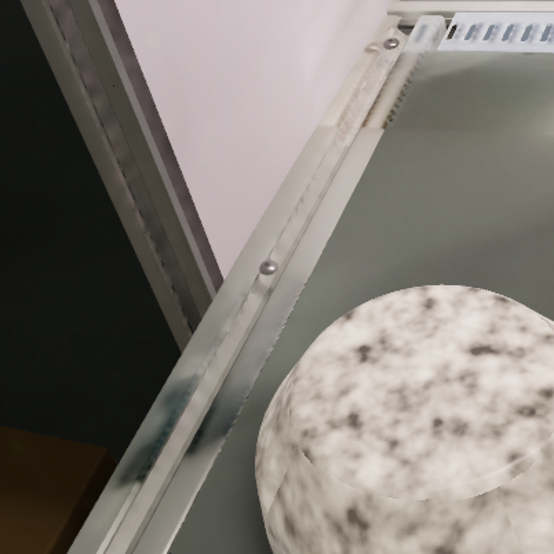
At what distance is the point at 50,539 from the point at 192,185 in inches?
14.78

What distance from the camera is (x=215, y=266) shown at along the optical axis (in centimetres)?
53.2

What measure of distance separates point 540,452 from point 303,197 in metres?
0.27

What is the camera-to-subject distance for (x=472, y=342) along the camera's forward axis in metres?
0.37

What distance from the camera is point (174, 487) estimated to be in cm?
43.5

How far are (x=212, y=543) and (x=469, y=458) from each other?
12.6 cm

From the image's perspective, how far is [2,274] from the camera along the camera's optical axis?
5.956 feet

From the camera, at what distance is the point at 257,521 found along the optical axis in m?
0.41

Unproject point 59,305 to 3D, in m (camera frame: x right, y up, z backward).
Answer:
(-0.364, -0.047, -1.721)

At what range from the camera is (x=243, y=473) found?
43.2cm

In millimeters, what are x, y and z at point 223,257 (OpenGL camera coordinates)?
(-27, 10, -521)

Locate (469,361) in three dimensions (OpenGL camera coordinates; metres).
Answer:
(0.067, -0.030, -0.362)

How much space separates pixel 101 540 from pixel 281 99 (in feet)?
0.83

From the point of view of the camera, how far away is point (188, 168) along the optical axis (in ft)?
1.58

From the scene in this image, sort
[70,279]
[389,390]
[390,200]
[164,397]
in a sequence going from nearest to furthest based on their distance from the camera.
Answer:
1. [389,390]
2. [164,397]
3. [390,200]
4. [70,279]

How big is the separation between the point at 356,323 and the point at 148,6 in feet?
0.53

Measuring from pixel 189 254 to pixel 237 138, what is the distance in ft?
0.22

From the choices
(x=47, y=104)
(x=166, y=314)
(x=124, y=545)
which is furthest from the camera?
(x=47, y=104)

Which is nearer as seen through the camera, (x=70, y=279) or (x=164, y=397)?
(x=164, y=397)

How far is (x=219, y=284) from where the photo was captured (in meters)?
0.54

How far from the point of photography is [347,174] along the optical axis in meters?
0.56

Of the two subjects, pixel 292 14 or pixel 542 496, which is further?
pixel 292 14

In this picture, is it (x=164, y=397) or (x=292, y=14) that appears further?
(x=292, y=14)
